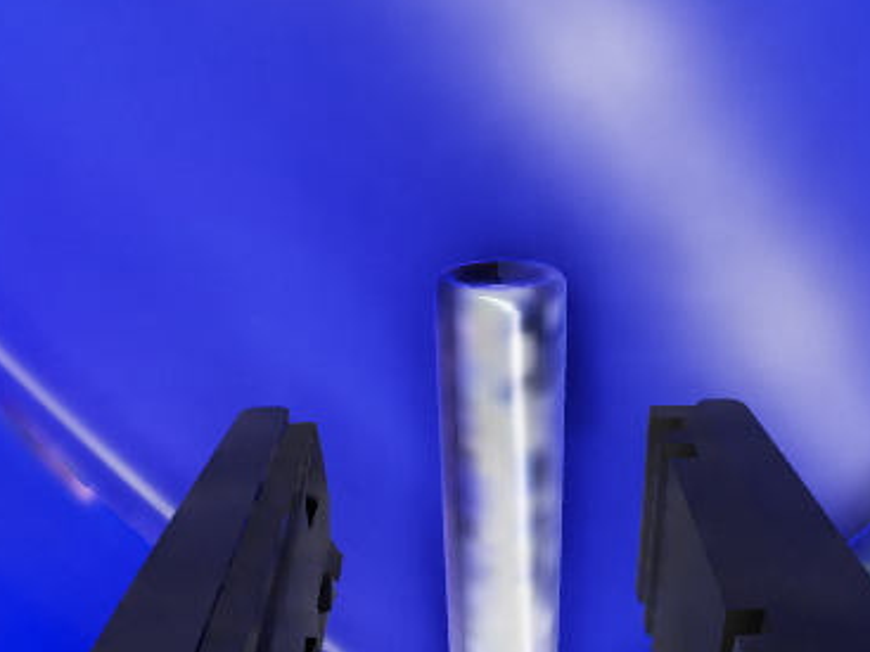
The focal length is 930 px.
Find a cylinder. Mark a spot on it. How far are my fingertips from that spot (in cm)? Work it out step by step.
Where the fingertips would meet: at (494, 501), depth ≈ 7.0 cm
Cylinder: at (499, 465), depth ≈ 7.6 cm
Forward = object depth - fingertip depth = 7.6 - 7.0 = 0.6 cm
Right of the fingertips ≈ 0.0 cm
Down from the fingertips ≈ -0.3 cm
Straight-line distance = √(forward² + right² + down²) = √(0.6² + 0.0² + (-0.3)²) = 0.7 cm
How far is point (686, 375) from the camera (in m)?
0.085
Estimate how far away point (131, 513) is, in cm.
8.6
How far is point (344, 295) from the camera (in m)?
0.080
